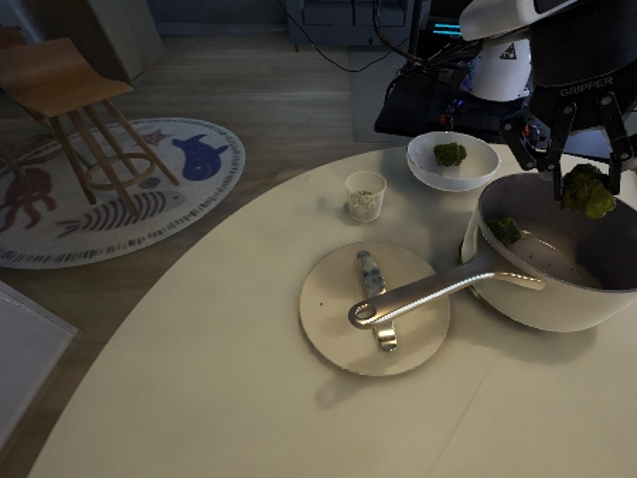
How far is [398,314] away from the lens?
0.24 meters

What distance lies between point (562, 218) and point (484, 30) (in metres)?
0.34

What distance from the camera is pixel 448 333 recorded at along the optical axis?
0.35 meters

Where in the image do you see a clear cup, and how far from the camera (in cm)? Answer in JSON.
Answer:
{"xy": [372, 180], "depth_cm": 50.5}

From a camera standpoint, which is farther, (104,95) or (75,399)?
(104,95)

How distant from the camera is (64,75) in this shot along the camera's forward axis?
1494mm

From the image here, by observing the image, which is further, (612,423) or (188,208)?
(188,208)

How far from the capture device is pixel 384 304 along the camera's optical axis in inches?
9.53

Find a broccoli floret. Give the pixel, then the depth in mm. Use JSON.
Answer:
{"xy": [593, 190], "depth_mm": 243}

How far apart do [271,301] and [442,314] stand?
0.23 m

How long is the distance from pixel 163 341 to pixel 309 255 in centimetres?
21.8

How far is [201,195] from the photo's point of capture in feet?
5.99

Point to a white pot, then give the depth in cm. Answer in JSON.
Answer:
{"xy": [583, 293], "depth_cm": 24.3}

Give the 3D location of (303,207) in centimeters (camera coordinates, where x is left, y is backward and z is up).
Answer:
(2.0, -54.7, 6.0)

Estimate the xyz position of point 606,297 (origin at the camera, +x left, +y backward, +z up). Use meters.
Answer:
(-0.279, -0.239, -0.057)

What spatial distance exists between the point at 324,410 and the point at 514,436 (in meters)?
0.20

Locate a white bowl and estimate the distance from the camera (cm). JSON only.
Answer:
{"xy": [448, 178], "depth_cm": 47.9}

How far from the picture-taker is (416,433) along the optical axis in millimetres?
285

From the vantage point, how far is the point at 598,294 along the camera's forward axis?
239 mm

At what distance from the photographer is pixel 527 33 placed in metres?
0.22

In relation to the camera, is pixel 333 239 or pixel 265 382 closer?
pixel 265 382
